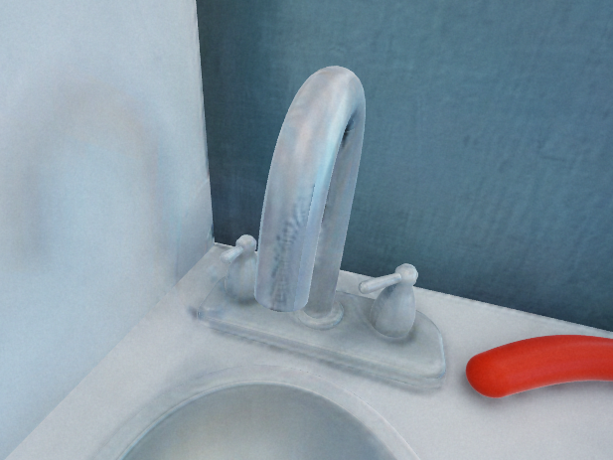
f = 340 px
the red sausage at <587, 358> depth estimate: 19.6 cm
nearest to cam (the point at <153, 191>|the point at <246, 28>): The point at <153, 191>
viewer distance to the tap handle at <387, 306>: 20.7 cm
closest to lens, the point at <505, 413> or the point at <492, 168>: The point at <505, 413>
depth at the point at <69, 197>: 14.5 cm
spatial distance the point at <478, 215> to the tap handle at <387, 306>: 11.2 cm
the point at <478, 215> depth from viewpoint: 26.4 cm
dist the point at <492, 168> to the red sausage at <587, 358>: 12.4 cm
